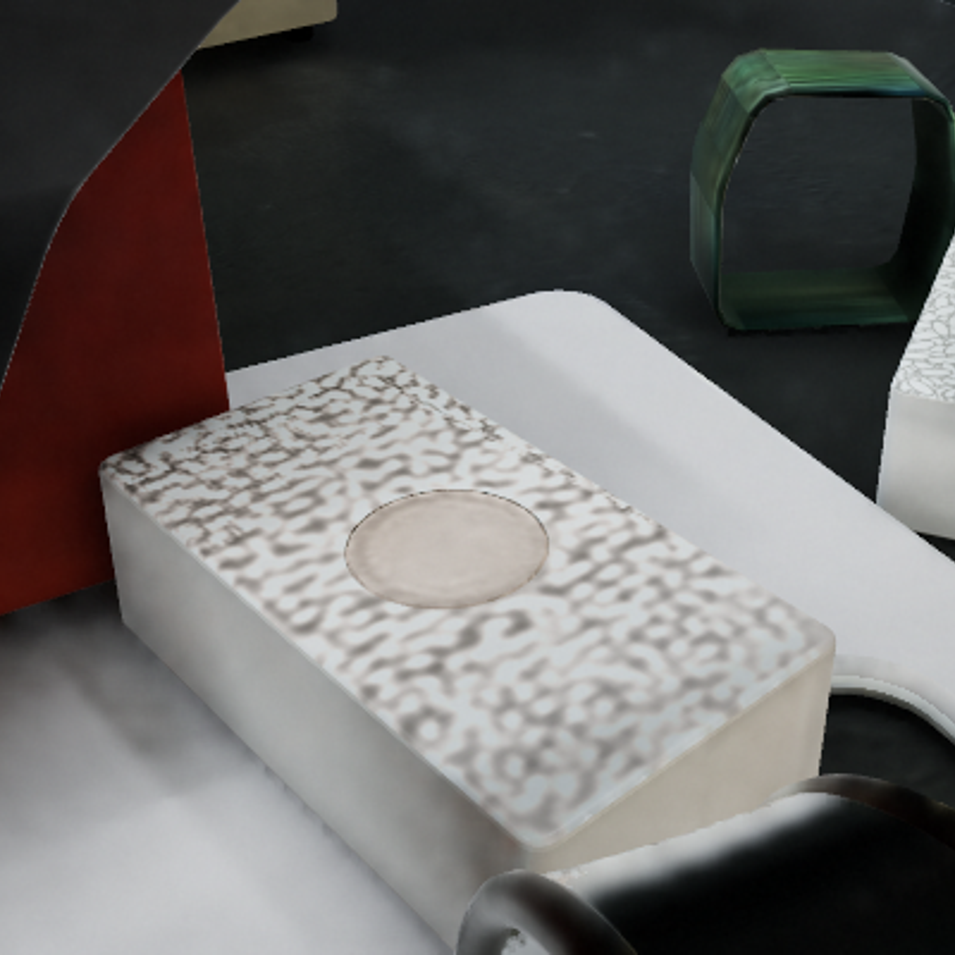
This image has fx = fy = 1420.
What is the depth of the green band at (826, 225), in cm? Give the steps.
Actual size ≈ 4.4 cm
Edge pixels: (826, 50), (826, 327)
Size in pixels = 327 - 50 = 277 px
Depth = focal length * actual size / size in pixels = 1420 * 4.4 / 277 = 22.6 cm
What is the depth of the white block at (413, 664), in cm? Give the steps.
Actual size ≈ 4.2 cm
Edge pixels: (291, 789), (594, 483)
Size in pixels = sqrt((594 - 291)^2 + (789 - 483)^2) = 431 px
Depth = focal length * actual size / size in pixels = 1420 * 4.2 / 431 = 13.8 cm
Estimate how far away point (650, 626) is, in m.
0.128
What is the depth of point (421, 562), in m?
0.135
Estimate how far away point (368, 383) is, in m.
0.162
